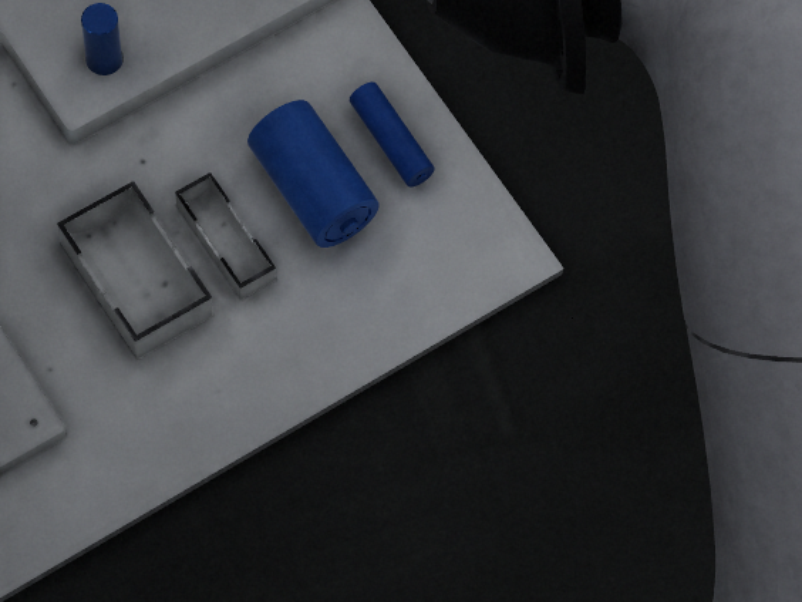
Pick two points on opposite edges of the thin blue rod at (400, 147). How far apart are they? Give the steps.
Real size ≈ 5.2 cm
Edges: (358, 86), (424, 181)
Size in pixels = √((424 - 358)² + (181 - 86)²) = 116 px
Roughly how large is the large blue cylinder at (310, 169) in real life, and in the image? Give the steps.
Real size ≈ 6.5 cm
Edges: (270, 112), (355, 234)
Size in pixels = √((355 - 270)² + (234 - 112)²) = 149 px
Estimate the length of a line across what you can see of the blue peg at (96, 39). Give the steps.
Real size ≈ 1.5 cm
Edges: (84, 41), (119, 37)
Size in pixels = √((119 - 84)² + (41 - 37)²) = 35 px
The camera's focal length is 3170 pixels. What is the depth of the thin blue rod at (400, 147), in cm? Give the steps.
Depth = focal length · real size / size in pixels = 3170 · 5.2 / 116 = 142.1 cm
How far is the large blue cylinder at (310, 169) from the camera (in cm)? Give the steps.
Depth = focal length · real size / size in pixels = 3170 · 6.5 / 149 = 138.3 cm
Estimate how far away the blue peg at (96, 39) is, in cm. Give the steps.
Depth = focal length · real size / size in pixels = 3170 · 1.5 / 35 = 135.9 cm
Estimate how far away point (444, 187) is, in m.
1.413
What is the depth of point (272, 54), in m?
1.437
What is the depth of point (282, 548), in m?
1.346
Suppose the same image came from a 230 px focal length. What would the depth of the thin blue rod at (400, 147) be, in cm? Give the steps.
Depth = focal length · real size / size in pixels = 230 · 5.2 / 116 = 10.3 cm
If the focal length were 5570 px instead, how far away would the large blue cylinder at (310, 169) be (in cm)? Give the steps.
Depth = focal length · real size / size in pixels = 5570 · 6.5 / 149 = 243.0 cm
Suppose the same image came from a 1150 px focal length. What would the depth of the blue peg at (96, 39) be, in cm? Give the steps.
Depth = focal length · real size / size in pixels = 1150 · 1.5 / 35 = 49.3 cm
